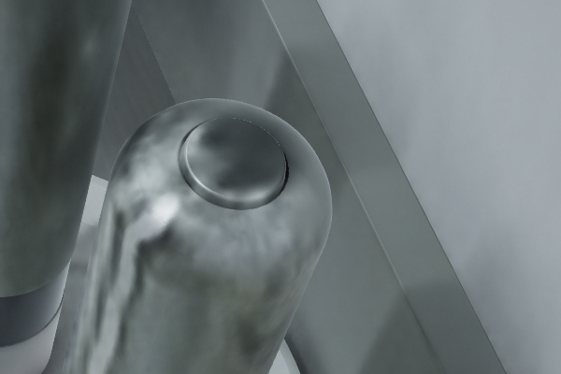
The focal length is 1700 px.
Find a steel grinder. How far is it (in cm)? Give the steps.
Location: (176, 304)
Endpoints: (94, 238), (304, 290)
Apparent size = √((304 − 94)² + (290 − 238)²) = 216 px
Actual size ≈ 4.8 cm
Distance from the camera = focal length × actual size / apparent size = 1700 × 4.8 / 216 = 37.8 cm
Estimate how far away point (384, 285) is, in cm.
51.2
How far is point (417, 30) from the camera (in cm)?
50.4
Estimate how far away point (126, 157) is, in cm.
36.4
